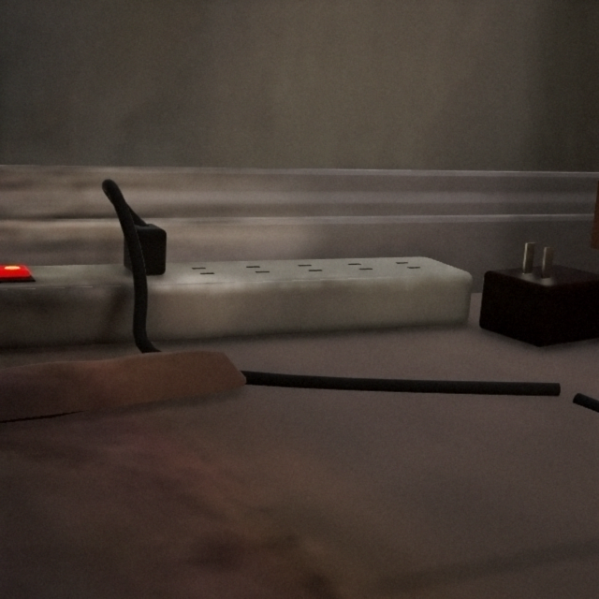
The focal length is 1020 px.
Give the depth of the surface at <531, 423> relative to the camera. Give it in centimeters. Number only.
39.3

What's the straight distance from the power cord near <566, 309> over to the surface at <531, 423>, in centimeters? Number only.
12.9

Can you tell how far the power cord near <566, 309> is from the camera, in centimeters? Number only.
50.6

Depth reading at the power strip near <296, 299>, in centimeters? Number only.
49.6

